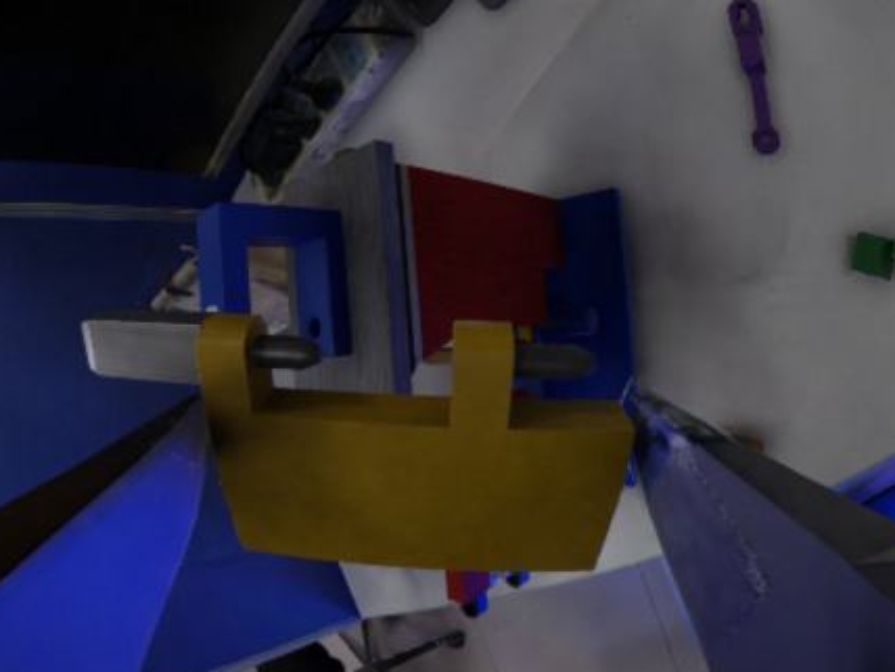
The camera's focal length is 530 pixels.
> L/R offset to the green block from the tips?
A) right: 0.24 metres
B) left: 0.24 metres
A) right: 0.24 metres
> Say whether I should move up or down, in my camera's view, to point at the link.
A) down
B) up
B) up
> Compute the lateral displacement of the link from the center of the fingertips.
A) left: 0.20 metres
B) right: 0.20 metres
B) right: 0.20 metres
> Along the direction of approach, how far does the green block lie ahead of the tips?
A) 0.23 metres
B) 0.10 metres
B) 0.10 metres
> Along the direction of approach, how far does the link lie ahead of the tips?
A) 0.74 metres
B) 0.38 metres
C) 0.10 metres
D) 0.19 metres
D) 0.19 metres
